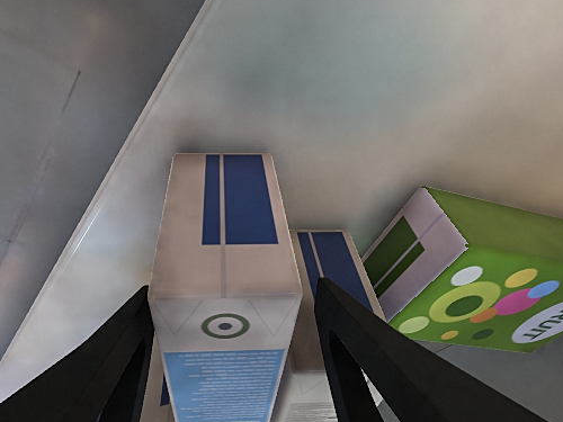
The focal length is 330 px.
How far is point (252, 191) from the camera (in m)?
0.112
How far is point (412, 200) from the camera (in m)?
0.148
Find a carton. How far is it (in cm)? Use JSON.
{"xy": [214, 262], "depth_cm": 8.8}
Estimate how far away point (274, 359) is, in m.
0.101
